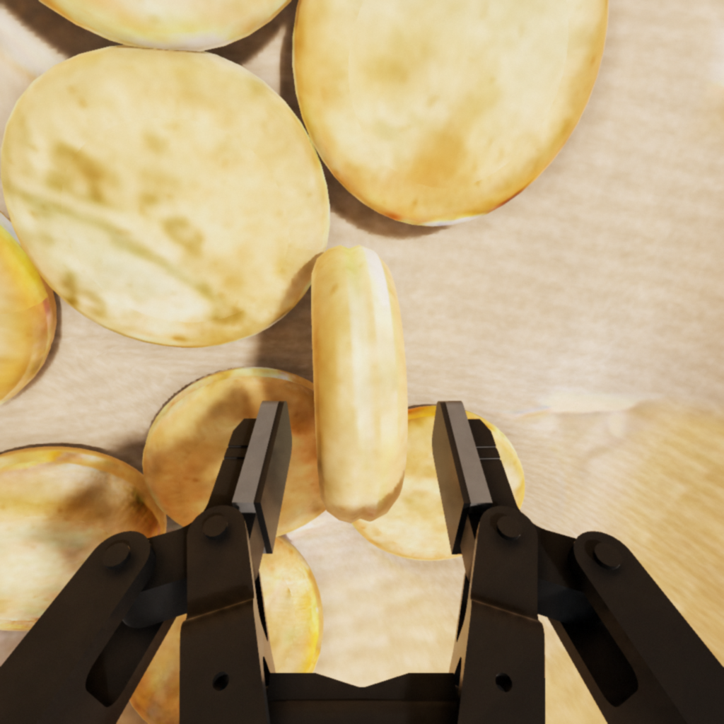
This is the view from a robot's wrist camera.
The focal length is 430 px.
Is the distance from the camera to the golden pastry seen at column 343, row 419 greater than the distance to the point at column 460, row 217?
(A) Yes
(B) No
(B) No
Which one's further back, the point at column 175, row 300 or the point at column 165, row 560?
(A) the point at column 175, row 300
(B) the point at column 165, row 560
(A) the point at column 175, row 300
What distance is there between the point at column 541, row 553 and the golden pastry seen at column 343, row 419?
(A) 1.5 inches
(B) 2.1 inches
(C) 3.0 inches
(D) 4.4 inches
(B) 2.1 inches
